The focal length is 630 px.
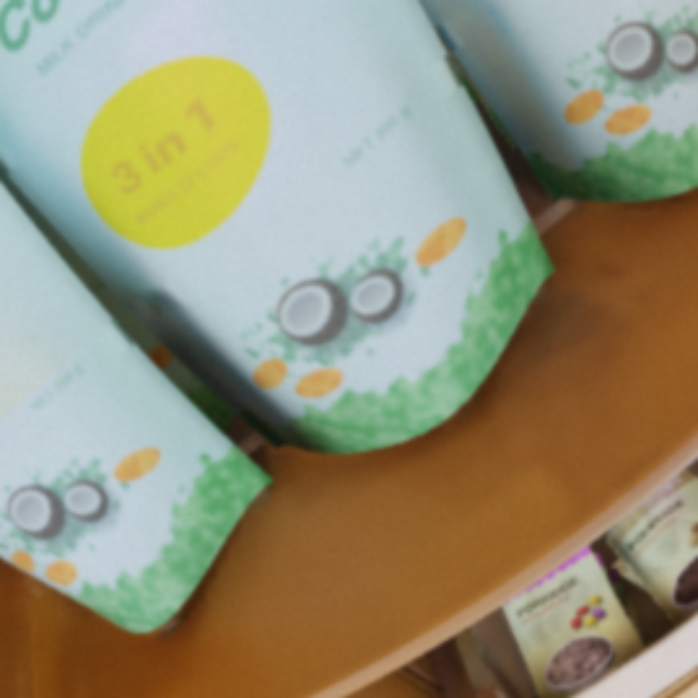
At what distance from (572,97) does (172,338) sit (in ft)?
0.55

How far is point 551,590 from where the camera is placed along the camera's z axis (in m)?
0.58

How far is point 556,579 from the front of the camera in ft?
1.92

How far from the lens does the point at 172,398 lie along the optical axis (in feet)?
0.71

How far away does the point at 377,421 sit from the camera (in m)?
0.21

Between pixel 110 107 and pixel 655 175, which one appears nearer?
pixel 110 107

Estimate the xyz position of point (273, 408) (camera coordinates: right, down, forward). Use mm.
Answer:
(-27, 22, 224)

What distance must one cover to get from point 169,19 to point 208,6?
1.1 cm

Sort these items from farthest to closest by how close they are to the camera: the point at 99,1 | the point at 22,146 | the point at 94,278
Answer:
the point at 94,278
the point at 22,146
the point at 99,1

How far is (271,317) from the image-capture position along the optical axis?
189mm

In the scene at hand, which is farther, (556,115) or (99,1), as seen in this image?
(556,115)

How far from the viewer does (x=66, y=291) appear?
19.3 centimetres

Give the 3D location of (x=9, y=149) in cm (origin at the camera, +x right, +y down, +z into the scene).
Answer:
(-11.4, -5.9, 17.9)

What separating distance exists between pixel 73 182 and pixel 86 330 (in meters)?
0.05

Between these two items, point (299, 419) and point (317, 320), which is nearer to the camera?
point (317, 320)

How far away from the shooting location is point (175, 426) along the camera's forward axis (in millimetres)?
219

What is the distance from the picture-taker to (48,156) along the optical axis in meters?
0.18

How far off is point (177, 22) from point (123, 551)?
0.577ft

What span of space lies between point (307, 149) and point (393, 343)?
0.209 feet

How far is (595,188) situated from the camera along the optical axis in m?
0.22

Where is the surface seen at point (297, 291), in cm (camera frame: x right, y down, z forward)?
(-1.5, -1.6, 18.3)

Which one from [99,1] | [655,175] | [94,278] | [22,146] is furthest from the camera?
[94,278]

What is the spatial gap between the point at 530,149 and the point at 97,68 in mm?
163
